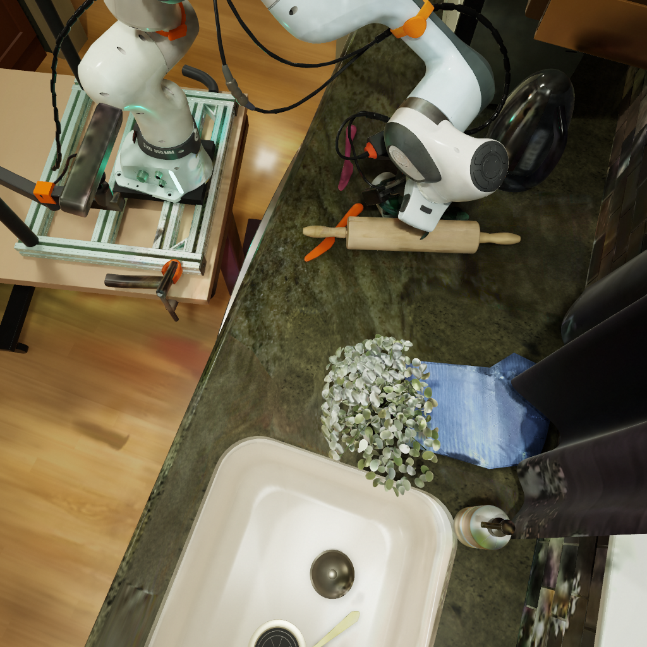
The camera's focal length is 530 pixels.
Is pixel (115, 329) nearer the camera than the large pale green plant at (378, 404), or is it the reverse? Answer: The large pale green plant at (378, 404).
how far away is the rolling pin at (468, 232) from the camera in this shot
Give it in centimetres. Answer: 100.8 cm.
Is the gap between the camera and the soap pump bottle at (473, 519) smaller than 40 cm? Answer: No.
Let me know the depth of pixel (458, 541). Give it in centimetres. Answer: 87.2 cm.
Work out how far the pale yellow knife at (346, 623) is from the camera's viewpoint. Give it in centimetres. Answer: 101.4 cm.
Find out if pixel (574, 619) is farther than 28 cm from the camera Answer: Yes.
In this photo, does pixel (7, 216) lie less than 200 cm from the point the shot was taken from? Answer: Yes.
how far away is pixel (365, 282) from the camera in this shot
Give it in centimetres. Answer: 103.6 cm.
